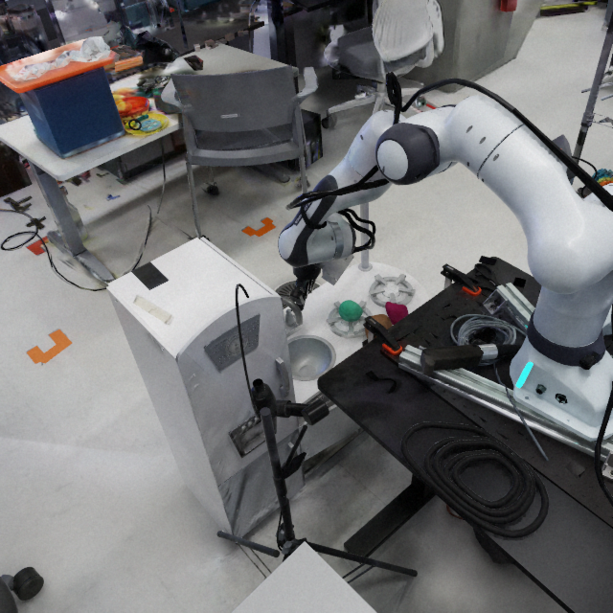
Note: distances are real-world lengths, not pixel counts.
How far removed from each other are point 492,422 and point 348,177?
551mm

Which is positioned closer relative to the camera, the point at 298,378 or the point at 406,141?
the point at 406,141

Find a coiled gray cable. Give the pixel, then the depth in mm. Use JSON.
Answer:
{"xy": [480, 323], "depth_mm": 1285}

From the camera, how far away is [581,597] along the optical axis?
2.948ft

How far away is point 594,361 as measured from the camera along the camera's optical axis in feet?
3.20

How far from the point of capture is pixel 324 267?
4.818ft

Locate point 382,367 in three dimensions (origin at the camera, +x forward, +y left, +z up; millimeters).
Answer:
(1249, -161, -129)

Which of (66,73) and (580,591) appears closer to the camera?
(580,591)

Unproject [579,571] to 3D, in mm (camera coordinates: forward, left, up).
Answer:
(926, -430, -416)

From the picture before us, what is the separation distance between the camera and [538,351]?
40.65 inches

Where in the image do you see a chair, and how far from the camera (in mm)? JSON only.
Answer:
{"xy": [400, 53], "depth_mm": 3034}

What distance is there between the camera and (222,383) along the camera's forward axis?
1249 millimetres

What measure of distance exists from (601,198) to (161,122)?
6.507 feet

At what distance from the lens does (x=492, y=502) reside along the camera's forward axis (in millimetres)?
993

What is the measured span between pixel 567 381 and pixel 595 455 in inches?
4.97

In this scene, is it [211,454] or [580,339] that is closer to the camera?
[580,339]

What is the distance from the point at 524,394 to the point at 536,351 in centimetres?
9.4

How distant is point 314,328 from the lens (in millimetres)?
1698

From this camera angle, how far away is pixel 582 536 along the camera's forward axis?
3.165 feet
